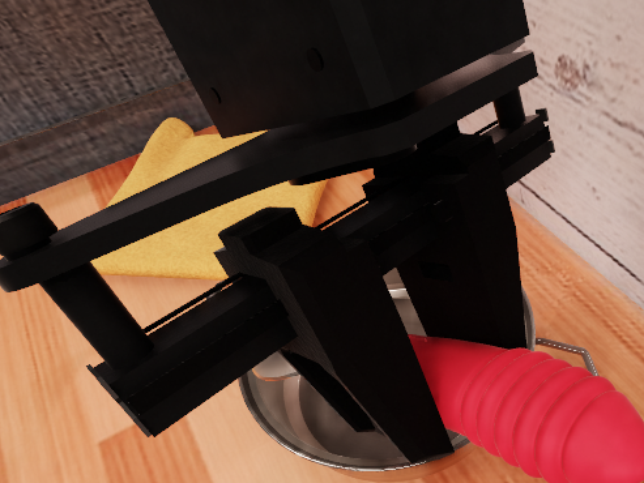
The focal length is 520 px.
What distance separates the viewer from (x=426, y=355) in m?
0.106

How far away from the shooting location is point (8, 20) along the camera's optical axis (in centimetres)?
31.0

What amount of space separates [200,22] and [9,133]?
0.289 m

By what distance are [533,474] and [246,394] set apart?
4.42 inches

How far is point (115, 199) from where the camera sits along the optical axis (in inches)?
11.86

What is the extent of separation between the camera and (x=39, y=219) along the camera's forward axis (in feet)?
0.241

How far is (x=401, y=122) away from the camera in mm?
60

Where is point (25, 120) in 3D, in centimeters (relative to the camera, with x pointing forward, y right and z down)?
(33.4, -14.4, -5.5)

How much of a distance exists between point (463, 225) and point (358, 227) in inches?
0.76

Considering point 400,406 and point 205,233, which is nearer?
point 400,406

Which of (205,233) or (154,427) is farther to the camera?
(205,233)

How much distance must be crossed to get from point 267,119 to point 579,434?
0.064 meters

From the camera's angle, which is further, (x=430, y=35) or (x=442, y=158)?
(x=442, y=158)

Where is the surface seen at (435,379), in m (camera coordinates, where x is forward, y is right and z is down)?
(0.098, 0.023, 0.027)

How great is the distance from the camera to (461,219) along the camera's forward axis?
0.094 m

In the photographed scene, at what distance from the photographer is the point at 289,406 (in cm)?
19.5

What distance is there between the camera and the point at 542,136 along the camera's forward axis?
11.5cm

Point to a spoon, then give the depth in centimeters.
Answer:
[561,430], 6.9 centimeters
